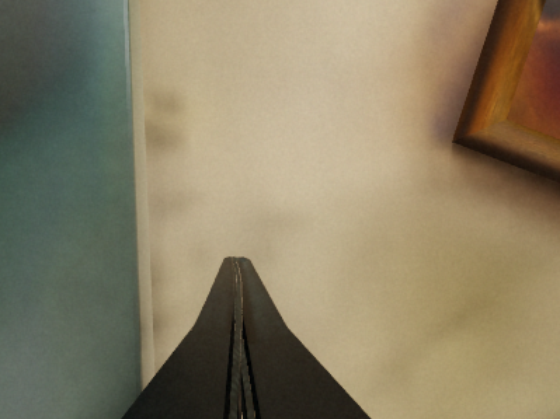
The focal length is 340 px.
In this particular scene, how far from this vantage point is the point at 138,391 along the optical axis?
0.067 meters

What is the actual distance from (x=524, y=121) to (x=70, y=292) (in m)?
0.162

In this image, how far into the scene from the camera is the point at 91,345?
0.065 metres

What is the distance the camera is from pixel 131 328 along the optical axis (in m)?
0.067

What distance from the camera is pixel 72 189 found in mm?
65

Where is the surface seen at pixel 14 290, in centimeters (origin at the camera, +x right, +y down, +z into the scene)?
(-5.4, 1.6, 6.1)

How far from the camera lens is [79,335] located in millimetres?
64

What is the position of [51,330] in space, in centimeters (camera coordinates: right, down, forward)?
(-4.6, 2.4, 6.3)

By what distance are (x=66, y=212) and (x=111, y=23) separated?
0.045 metres

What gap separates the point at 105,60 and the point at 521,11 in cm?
17.4

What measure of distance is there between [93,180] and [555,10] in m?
0.183

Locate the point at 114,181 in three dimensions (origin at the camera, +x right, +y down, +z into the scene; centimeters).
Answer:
(-3.7, -0.6, 6.7)

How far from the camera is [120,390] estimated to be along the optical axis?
0.217 ft

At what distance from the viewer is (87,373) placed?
65 millimetres

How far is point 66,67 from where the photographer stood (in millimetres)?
65

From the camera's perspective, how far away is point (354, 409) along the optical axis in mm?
49

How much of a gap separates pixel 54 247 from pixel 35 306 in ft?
0.039

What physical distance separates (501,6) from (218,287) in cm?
18.8
